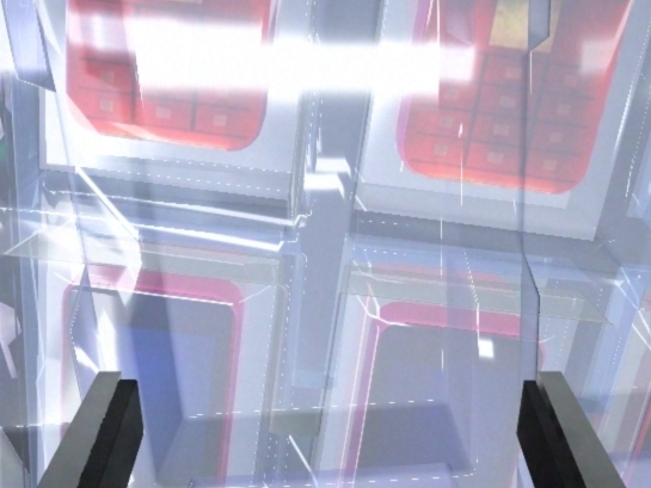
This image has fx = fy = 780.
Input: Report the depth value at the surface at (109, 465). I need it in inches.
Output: 4.7 in
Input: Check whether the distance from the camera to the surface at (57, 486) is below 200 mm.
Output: Yes
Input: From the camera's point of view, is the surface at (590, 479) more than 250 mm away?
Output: No
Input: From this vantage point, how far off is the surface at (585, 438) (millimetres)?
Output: 122 mm
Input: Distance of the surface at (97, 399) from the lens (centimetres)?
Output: 13.0 cm
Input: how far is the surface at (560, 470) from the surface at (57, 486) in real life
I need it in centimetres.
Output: 7.4 cm
